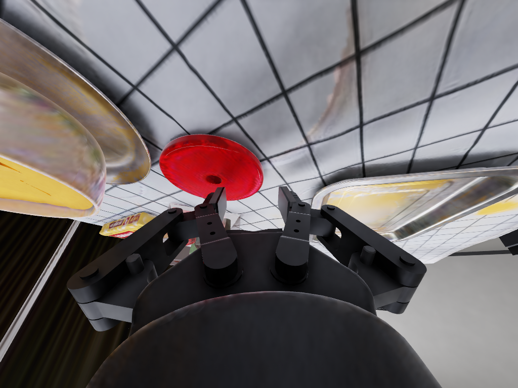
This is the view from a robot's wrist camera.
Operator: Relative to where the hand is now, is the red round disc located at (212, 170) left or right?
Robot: Left
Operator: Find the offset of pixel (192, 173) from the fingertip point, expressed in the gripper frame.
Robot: 55mm left / 21mm up / 11mm forward
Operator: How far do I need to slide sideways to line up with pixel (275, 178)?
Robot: 26mm right
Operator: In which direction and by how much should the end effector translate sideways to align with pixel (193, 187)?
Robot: 62mm left
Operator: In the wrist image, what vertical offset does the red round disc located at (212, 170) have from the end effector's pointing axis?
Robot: 25mm up
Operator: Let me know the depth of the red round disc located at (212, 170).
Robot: ~148mm
